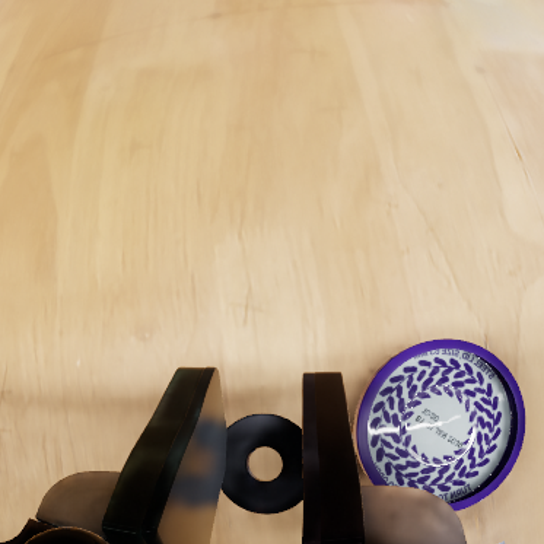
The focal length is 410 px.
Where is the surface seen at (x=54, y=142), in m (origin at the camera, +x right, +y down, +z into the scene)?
(-0.121, -0.069, 0.193)

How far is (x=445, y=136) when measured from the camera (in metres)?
0.175

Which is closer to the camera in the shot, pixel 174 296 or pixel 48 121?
pixel 174 296

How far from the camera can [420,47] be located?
19.4 cm

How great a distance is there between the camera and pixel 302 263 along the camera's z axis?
161 mm

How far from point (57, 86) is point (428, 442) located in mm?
270

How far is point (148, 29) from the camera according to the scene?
0.216 m

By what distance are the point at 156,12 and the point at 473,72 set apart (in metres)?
0.201

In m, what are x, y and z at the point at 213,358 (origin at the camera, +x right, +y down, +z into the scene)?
(-0.023, 0.033, 0.153)

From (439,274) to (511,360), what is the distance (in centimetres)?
4.7

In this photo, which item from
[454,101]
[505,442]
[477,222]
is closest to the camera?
[505,442]

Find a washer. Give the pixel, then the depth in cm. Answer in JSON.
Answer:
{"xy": [274, 438], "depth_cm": 7.5}

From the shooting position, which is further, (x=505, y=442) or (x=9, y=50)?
(x=9, y=50)

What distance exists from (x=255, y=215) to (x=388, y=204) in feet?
0.186

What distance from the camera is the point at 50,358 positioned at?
15.8cm

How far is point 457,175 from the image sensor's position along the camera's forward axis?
16.8cm

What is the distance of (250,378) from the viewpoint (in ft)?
0.490

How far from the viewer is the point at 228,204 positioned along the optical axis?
17.2 centimetres
